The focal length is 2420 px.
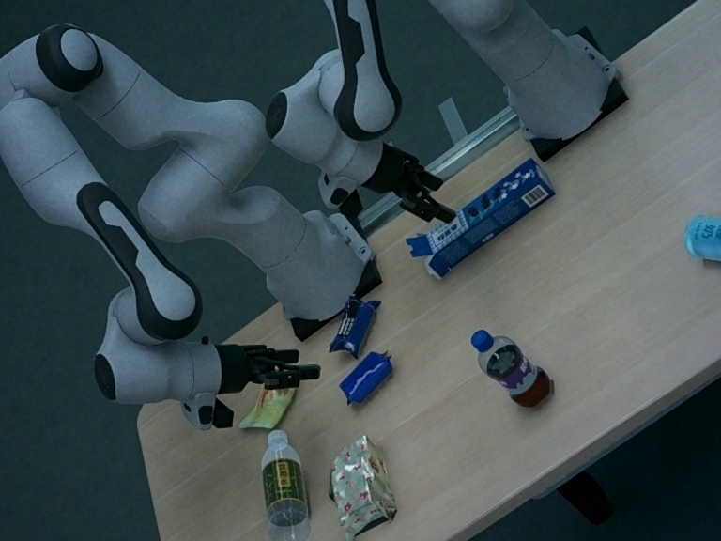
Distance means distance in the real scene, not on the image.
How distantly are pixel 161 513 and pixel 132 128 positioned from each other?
0.667m

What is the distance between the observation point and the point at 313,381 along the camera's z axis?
3915mm

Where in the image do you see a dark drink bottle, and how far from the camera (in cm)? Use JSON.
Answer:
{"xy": [497, 361], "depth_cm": 348.9}

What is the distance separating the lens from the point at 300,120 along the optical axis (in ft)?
11.701

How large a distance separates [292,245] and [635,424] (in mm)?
707

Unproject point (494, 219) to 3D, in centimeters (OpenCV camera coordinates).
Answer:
(21.1, -8.1, 381.7)

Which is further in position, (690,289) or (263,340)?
(263,340)

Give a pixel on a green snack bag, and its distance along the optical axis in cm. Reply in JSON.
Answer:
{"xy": [271, 405], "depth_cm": 390.8}

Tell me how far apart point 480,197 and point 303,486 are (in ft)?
1.765

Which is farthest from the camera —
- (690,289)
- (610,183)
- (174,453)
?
(174,453)

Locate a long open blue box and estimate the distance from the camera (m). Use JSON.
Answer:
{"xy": [522, 193], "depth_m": 3.796}

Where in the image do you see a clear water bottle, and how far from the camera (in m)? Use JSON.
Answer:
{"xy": [283, 482], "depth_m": 3.723}

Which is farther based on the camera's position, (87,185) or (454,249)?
(454,249)

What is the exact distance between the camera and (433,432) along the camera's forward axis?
3.671m

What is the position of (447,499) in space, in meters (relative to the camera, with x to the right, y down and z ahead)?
(0.128, 0.338, 3.569)

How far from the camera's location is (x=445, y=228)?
385.2 cm

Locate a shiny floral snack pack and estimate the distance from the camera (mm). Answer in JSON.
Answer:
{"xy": [364, 463], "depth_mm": 3668}

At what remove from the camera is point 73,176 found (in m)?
3.532

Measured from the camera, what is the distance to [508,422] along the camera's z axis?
3584 mm

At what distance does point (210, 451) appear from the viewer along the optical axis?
3973mm

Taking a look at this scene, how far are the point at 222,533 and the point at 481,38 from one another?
881 mm

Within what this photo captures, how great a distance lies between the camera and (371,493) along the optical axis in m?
3.627
